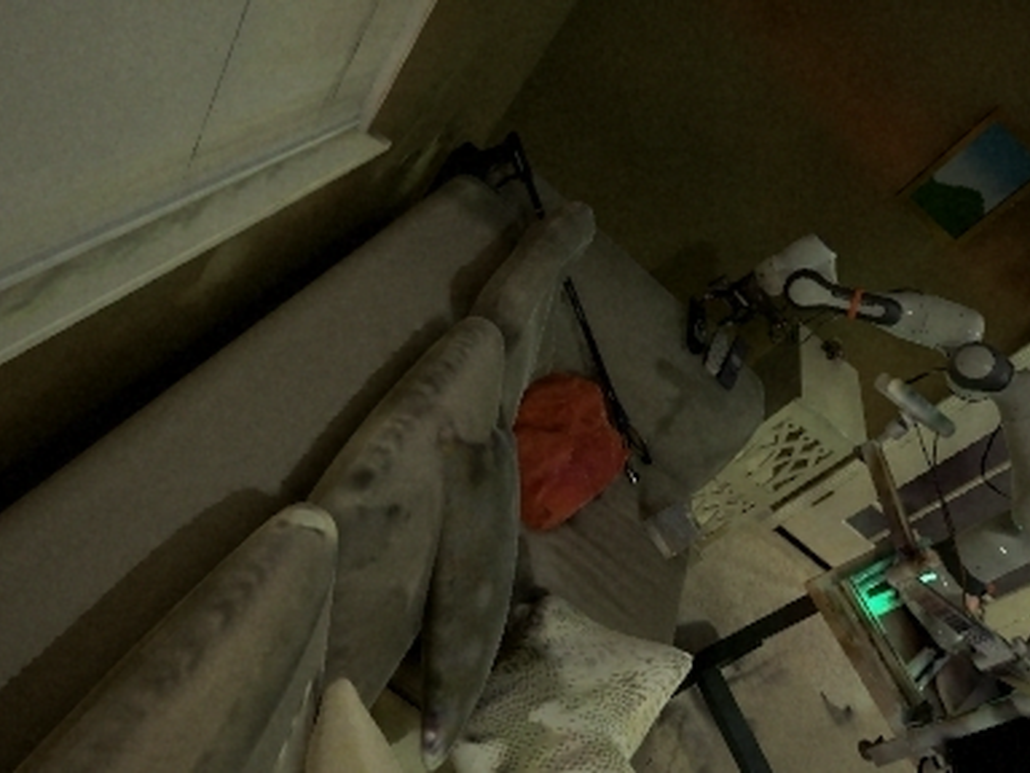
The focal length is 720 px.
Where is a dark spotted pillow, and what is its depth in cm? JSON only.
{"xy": [457, 578], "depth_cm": 101.0}
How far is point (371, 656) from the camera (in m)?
0.934
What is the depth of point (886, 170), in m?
2.077
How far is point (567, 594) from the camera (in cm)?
148.9
